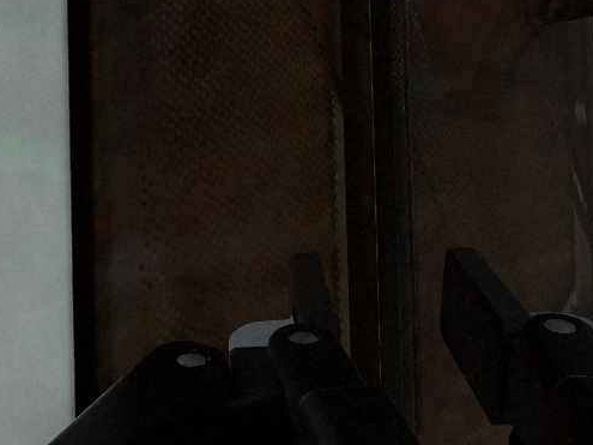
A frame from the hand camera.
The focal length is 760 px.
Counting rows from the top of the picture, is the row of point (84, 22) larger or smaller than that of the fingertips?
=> smaller
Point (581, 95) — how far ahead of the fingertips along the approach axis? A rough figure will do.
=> 0.29 metres
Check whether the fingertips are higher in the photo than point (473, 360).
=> yes
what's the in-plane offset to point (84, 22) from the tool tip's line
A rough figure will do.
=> 0.06 metres to the left and 0.06 metres up
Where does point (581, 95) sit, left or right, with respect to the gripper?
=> right
